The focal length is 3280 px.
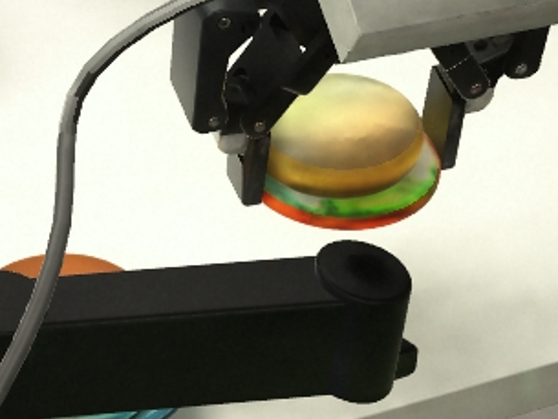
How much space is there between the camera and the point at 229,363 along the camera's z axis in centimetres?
88.0

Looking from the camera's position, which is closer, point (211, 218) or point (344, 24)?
point (344, 24)

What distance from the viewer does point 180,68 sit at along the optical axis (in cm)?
116.8

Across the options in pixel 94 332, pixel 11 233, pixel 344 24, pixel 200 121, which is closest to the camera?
pixel 94 332

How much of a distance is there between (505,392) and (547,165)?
129 mm

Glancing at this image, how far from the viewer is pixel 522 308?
126.2 cm

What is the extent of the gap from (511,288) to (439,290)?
0.092ft

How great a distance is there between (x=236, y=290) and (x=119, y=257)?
0.394 metres

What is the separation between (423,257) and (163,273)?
413 millimetres

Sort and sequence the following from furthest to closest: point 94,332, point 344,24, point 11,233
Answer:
1. point 11,233
2. point 344,24
3. point 94,332

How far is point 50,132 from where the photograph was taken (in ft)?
4.333

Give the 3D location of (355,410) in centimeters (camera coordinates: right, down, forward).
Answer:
(2.8, 7.4, 121.0)

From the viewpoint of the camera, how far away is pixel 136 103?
1.340m

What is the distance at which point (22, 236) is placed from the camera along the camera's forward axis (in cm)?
127.0

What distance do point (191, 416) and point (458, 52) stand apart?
16.5 centimetres

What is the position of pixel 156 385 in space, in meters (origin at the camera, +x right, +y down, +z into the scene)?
(-0.033, 0.047, 0.878)

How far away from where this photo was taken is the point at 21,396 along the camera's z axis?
86.6 cm

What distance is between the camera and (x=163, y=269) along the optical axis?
87.7 centimetres

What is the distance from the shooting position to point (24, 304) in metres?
0.860

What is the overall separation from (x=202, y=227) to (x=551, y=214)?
14.1 cm

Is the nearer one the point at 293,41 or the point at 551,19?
the point at 551,19

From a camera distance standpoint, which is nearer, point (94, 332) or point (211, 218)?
point (94, 332)

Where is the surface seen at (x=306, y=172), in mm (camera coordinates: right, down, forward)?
(10, -13, 1196)
